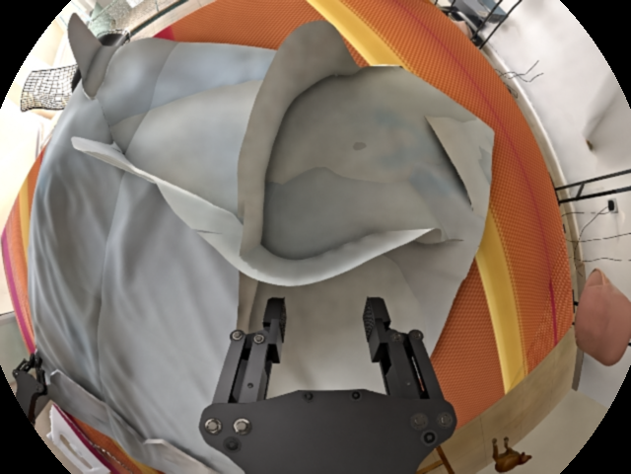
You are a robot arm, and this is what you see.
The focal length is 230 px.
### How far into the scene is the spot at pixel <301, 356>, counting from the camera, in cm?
The depth is 21.4 centimeters.

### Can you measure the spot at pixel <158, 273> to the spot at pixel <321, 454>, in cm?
~26.0 centimeters

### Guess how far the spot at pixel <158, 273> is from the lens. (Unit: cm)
The spot at pixel <158, 273> sits about 23.0 centimeters away.

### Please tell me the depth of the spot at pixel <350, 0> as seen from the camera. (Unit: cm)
I'd estimate 23.2 centimeters.

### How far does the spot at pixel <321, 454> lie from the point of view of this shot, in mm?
It's 50 millimeters away.

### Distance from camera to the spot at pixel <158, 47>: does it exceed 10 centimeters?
yes

